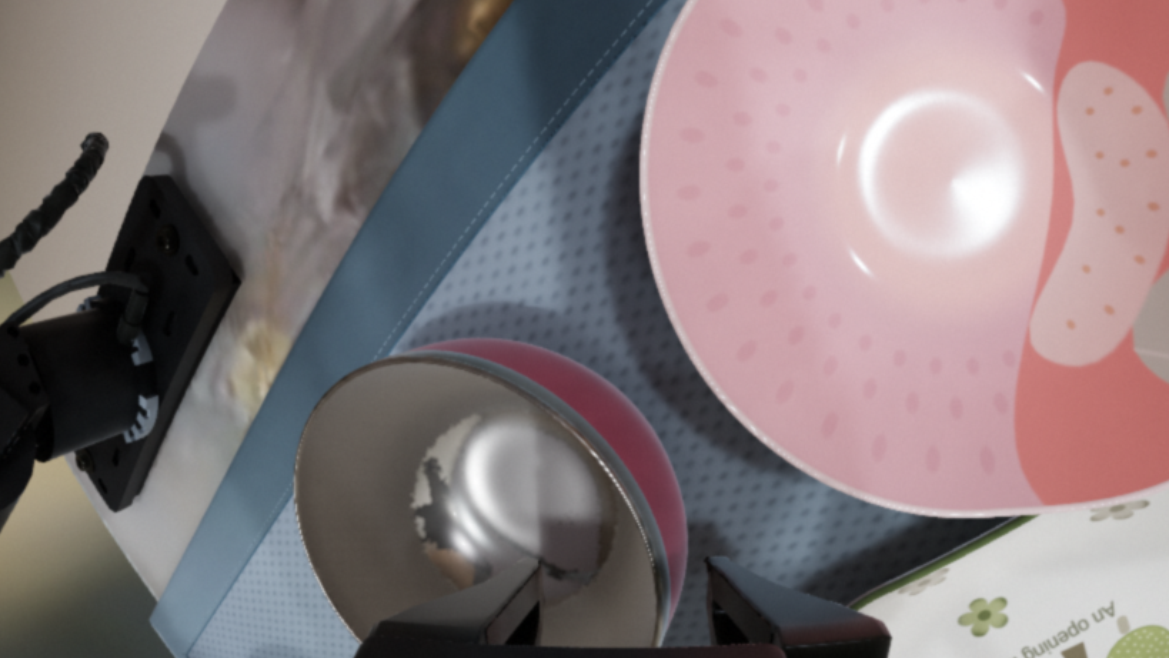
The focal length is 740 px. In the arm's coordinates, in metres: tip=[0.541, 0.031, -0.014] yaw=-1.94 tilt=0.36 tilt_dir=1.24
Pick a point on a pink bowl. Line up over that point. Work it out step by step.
Pink bowl: pixel (1028, 181)
Going straight down, the gripper lands at: (658, 530)
Offset right in the picture: about 0.096 m
Offset up in the picture: about 0.101 m
Picture right, in the arm's axes = (cos(yaw), sin(yaw)) = (cos(-1.94), sin(-1.94)) = (-0.361, -0.933)
Picture up, in the arm's axes = (-sin(yaw), cos(yaw)) = (0.933, -0.361)
Move = offset right * picture right + offset up * picture up = 0.096 * (-0.361, -0.933) + 0.101 * (0.933, -0.361) = (0.060, -0.126) m
Goal = tip + move = (0.541, 0.031) + (0.060, -0.126) = (0.601, -0.095) m
Distance to move = sqrt(0.060^2 + (-0.126)^2) = 0.140 m
Lined up before the move (within 0.02 m)? 0.140 >= 0.02, so no
